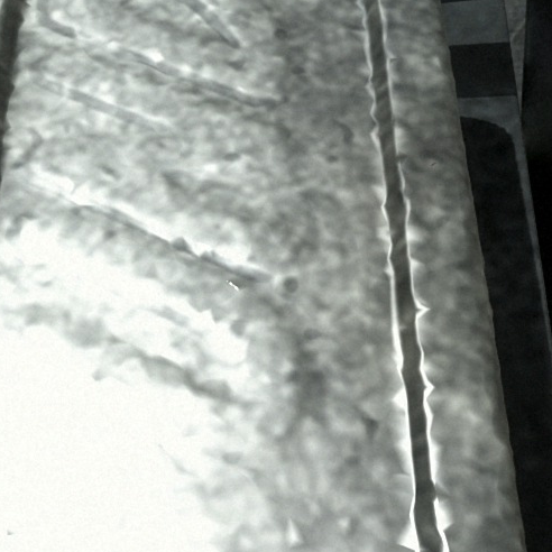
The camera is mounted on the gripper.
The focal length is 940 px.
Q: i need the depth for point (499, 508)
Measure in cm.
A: 6.8 cm.
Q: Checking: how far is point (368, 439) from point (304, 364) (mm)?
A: 8 mm.
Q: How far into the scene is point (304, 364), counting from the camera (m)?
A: 0.076 m.
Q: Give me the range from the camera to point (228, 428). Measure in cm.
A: 7.3 cm.
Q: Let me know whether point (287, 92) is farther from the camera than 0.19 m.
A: No.
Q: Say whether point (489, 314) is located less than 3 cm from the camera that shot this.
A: No.
